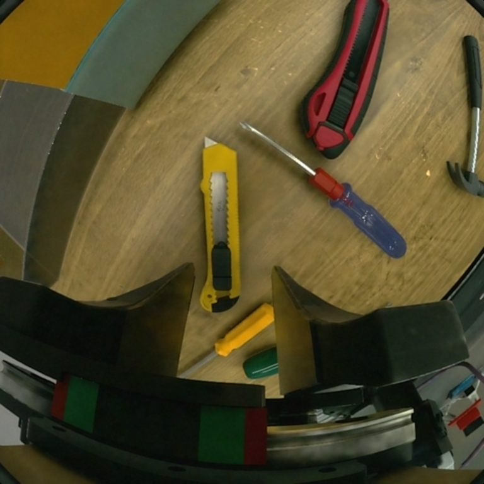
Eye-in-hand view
- how far left or right do the fingers have to go to be in line with the hammer @ (472, 184)
- 21.5cm right.
- Pixel (260, 72) is how far from the camera?
- Approximately 12.8cm.
- Q: lateral offset of pixel (205, 123) from the end effector's fingertips.
- 2.1cm left.
- What is the depth gap between the gripper fingertips and the hammer @ (472, 184), along the approach direction only?
- Approximately 5.3cm.
- How much do the fingers need to go left or right to get in line with pixel (260, 72)?
- 1.5cm right.
